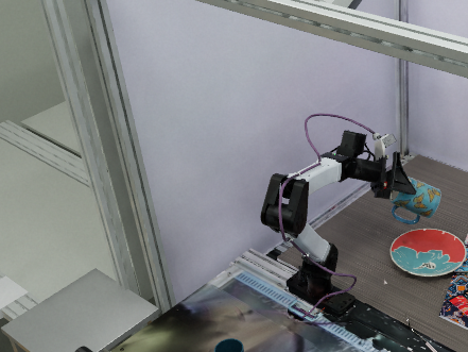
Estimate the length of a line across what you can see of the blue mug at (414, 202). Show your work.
True size ≈ 13.2 cm
Edges: (390, 192), (435, 211)
Apparent size = √((435 - 390)² + (211 - 192)²) = 49 px
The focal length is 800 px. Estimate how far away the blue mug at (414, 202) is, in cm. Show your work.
Depth = focal length · true size / apparent size = 800 · 13.2 / 49 = 215.5 cm
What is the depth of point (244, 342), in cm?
204.6
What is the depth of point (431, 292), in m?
2.165
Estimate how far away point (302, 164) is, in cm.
243.9
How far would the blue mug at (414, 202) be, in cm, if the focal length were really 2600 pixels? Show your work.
Depth = focal length · true size / apparent size = 2600 · 13.2 / 49 = 700.4 cm
